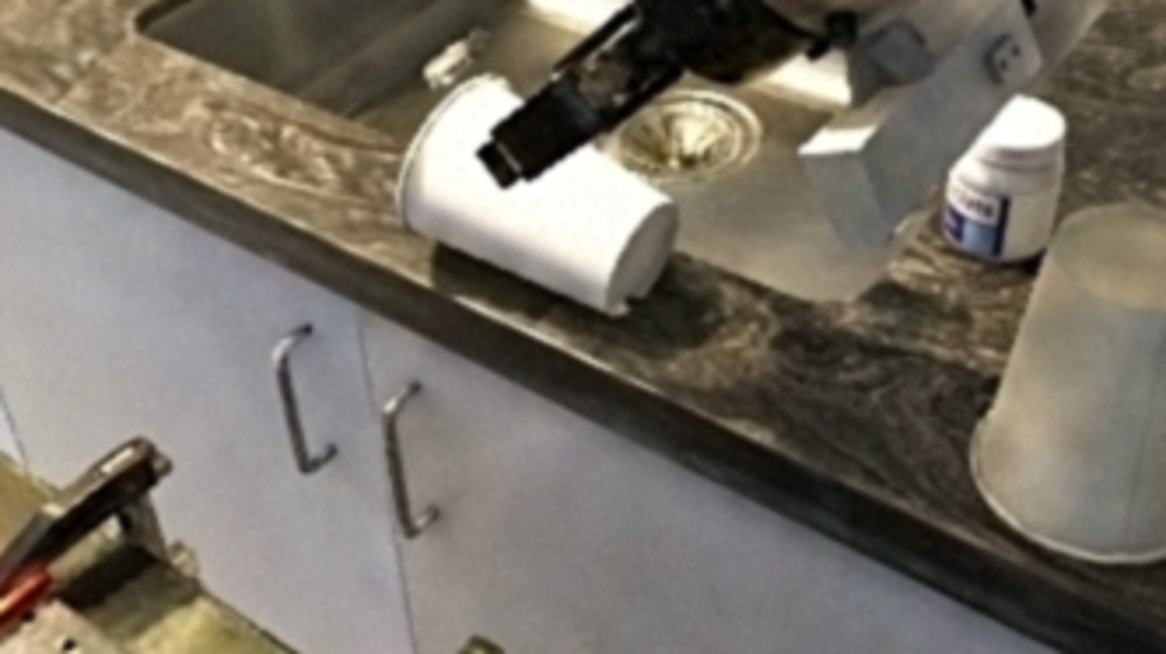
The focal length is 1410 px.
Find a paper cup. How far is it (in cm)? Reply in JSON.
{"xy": [1073, 417], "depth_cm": 50.0}
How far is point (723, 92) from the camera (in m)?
1.077
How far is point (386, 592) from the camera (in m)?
0.899
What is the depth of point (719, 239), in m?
0.930
